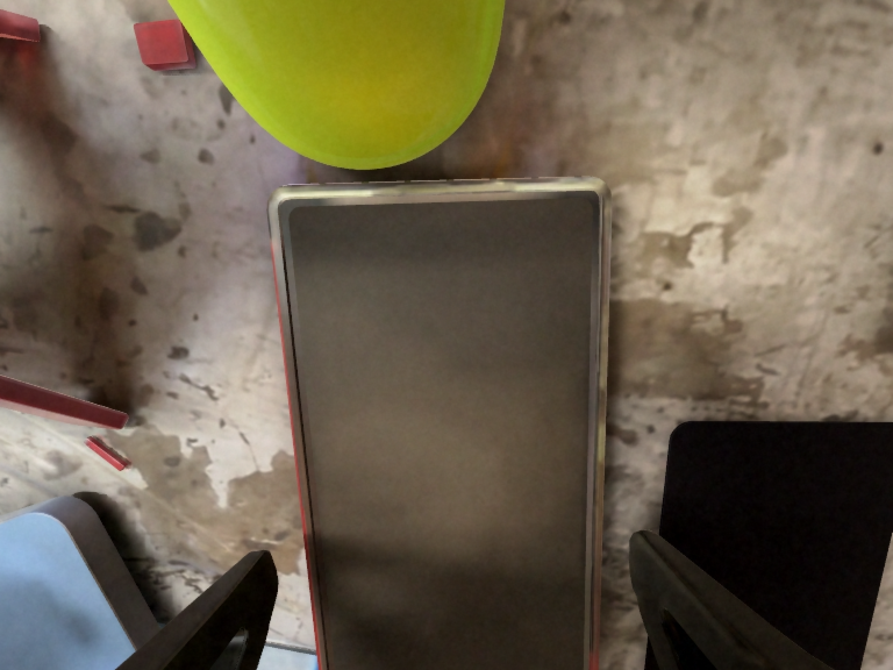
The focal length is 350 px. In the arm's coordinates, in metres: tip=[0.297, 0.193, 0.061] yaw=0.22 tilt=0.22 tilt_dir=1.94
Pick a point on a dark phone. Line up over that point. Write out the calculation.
Dark phone: at (416, 461)
Where the gripper would land: (452, 533)
Offset right in the image: about -0.008 m
Offset up in the image: about 0.022 m
Image right, in the arm's axes = (cos(yaw), sin(yaw)) = (cos(0.22), sin(0.22)) = (0.976, 0.218)
Image up, in the arm's axes = (-sin(yaw), cos(yaw)) = (-0.218, 0.976)
Move = offset right * image right + offset up * image up = -0.008 * (0.976, 0.218) + 0.022 * (-0.218, 0.976) = (-0.013, 0.020) m
New position = tip + move = (0.297, 0.193) + (-0.013, 0.020) = (0.284, 0.213) m
Distance to move = sqrt((-0.013)^2 + 0.020^2) = 0.024 m
Lined up before the move (within 0.02 m)? 0.024 >= 0.02, so no
